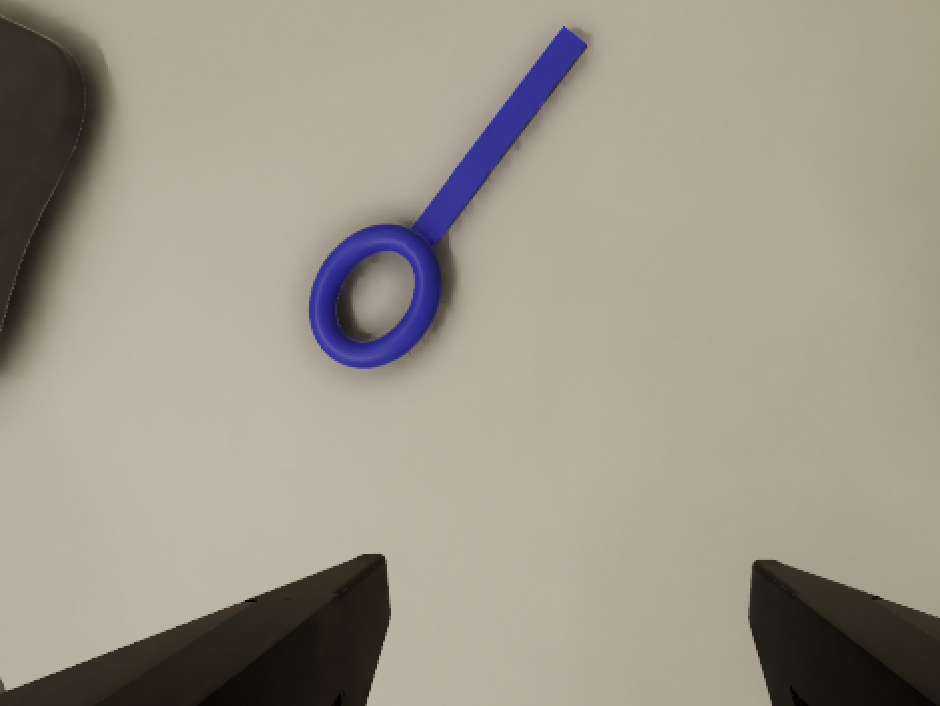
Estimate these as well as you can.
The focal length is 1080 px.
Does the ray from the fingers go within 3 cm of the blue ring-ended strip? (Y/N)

N

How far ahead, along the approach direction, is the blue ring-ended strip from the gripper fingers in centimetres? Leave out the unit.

15.6

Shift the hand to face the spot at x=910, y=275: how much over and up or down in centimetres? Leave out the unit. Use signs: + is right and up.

9.2, 0.5

